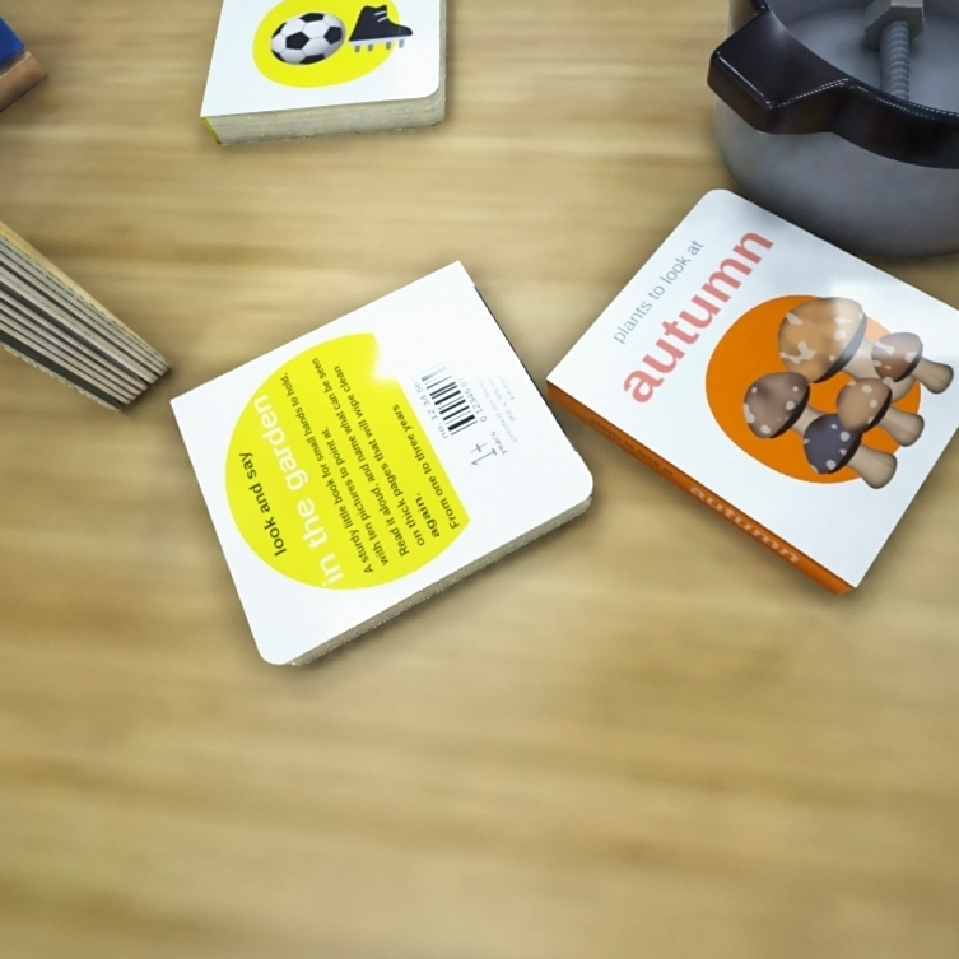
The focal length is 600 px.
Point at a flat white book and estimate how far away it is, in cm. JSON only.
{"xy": [369, 470], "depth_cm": 17.1}
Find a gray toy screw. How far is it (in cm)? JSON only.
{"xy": [902, 18], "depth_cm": 21.1}
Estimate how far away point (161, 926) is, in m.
0.147
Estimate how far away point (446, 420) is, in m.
0.174
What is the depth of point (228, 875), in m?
0.150
